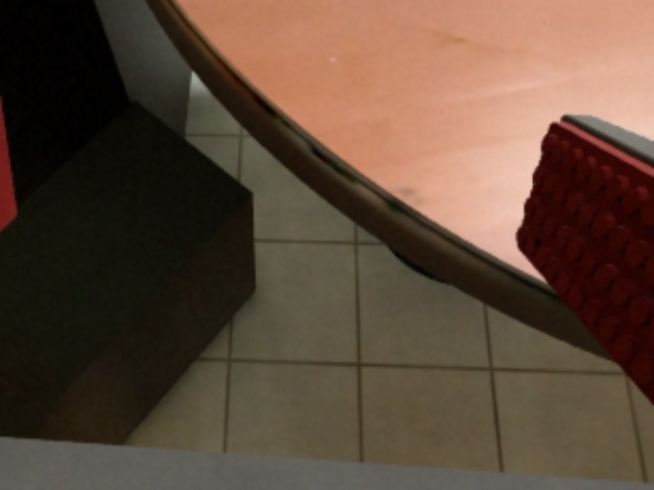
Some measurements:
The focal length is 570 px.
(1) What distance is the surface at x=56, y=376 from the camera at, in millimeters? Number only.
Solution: 499
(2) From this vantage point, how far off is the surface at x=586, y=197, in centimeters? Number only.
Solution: 8.3
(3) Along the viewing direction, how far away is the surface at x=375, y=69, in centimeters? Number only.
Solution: 18.7
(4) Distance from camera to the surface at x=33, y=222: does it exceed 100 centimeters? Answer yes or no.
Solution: No.
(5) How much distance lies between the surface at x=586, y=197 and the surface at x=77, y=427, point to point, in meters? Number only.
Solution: 0.628
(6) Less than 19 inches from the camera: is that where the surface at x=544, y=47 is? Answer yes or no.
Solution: Yes.
